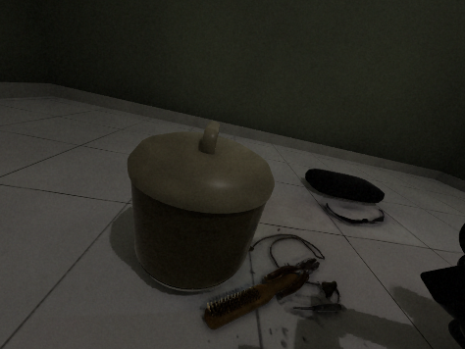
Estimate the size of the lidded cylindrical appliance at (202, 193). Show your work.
Real span ≈ 31.5 cm
Edges: (197, 132), (211, 288)
Apparent span = √((211 − 197)² + (288 − 132)²) = 157 px
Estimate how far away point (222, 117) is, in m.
1.75
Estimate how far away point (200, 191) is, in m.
0.26
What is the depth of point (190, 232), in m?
0.28
